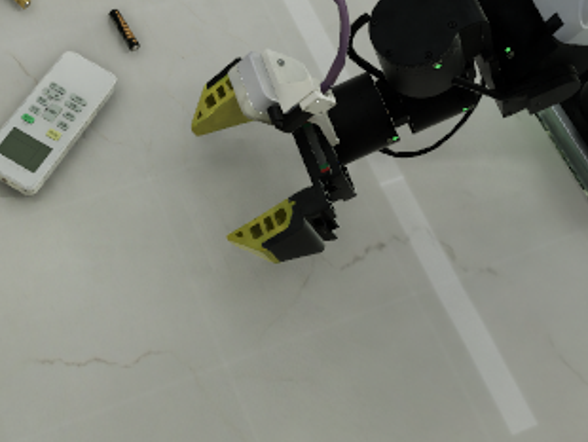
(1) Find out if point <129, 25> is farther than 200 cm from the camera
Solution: No.
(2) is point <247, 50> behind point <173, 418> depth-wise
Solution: Yes.
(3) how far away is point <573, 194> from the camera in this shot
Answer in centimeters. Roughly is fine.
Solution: 81 cm.
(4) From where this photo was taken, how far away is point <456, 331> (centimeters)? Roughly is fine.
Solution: 73 cm.
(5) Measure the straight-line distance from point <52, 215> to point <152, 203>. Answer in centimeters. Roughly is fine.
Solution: 8 cm.
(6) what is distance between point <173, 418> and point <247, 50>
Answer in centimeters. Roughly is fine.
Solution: 34 cm.
